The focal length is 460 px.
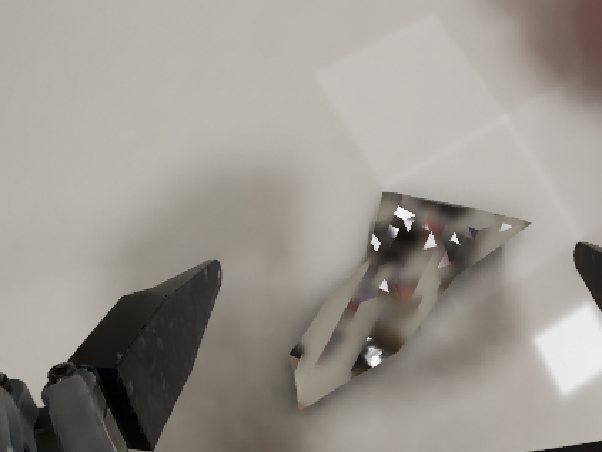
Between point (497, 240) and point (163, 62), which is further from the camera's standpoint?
point (163, 62)

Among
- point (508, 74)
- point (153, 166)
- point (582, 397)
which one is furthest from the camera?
point (153, 166)

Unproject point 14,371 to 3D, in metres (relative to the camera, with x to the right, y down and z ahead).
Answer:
(-0.149, 0.072, 0.199)

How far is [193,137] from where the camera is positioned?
0.623 ft

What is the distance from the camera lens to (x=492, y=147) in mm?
161

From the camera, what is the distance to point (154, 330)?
0.087 meters

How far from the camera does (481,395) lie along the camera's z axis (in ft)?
0.492

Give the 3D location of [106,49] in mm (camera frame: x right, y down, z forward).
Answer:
(-100, -90, 210)

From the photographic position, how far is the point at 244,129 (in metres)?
0.185

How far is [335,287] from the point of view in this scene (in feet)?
0.550

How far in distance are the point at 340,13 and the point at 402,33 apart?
0.029 m

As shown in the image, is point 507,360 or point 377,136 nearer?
point 507,360

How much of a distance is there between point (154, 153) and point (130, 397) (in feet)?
0.454

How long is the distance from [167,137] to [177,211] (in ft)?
0.110

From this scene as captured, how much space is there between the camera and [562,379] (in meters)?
0.143

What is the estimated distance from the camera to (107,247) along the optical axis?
193 mm

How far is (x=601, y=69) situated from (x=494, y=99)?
5.2cm
